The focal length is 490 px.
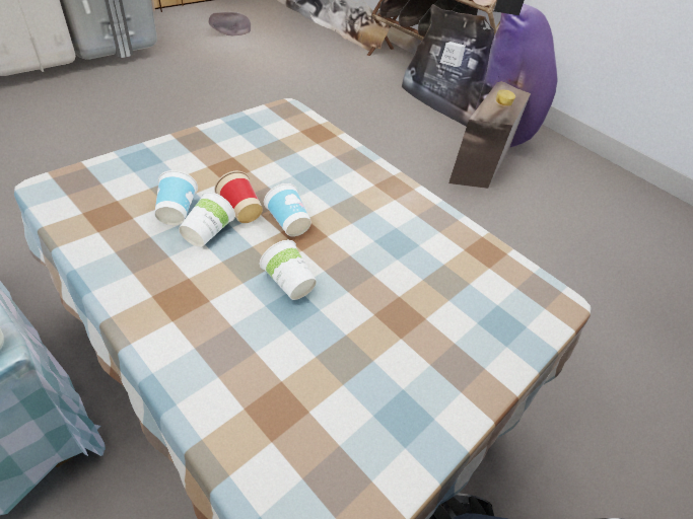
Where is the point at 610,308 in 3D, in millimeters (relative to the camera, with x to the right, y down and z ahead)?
(832, 154, 1498)

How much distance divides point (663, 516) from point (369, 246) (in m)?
0.91

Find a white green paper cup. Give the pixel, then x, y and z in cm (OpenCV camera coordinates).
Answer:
[284,270], at (-10.0, 1.7, 80.7)

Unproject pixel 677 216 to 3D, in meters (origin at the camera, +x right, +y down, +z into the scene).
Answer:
(1.324, -0.173, 1.883)

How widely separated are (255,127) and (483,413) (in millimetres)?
831

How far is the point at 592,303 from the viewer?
59.23 inches

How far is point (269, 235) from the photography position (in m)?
0.93

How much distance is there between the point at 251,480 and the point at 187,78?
6.497 ft

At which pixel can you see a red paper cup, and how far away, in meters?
(240, 189), 0.927 meters

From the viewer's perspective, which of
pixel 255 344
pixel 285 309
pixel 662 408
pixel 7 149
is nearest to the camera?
pixel 255 344

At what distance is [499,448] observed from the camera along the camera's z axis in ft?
3.76

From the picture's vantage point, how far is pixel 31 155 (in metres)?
1.71

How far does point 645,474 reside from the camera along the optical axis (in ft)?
3.73

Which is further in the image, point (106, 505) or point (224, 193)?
point (106, 505)

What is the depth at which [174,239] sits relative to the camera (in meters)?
0.90

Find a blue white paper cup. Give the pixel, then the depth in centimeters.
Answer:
(278, 206), 91.8 centimeters

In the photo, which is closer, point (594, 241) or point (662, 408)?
point (662, 408)

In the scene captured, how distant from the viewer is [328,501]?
618mm

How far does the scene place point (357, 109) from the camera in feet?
7.12

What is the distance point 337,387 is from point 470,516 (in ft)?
1.03
